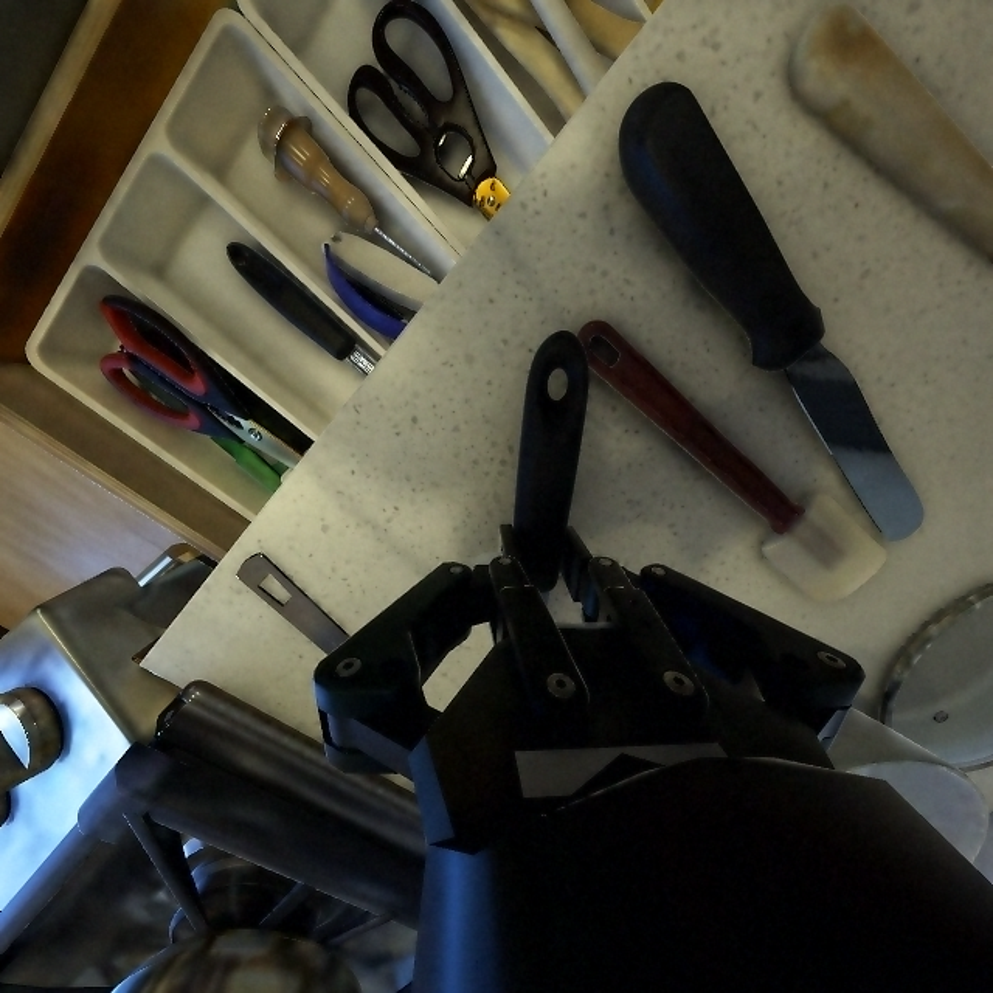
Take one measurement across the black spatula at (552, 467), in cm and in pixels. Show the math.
Physical size ≈ 2.6 cm
Endpoints: (518, 462), (576, 471)
Apparent size = √((576 - 518)² + (471 - 462)²) = 59 px
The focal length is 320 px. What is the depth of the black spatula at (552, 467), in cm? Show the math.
Depth = focal length · physical size / apparent size = 320 · 2.6 / 59 = 14.1 cm
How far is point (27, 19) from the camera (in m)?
0.164
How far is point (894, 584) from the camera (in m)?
0.216
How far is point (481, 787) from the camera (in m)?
0.055
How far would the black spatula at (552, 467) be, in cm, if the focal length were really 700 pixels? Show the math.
Depth = focal length · physical size / apparent size = 700 · 2.6 / 59 = 30.8 cm
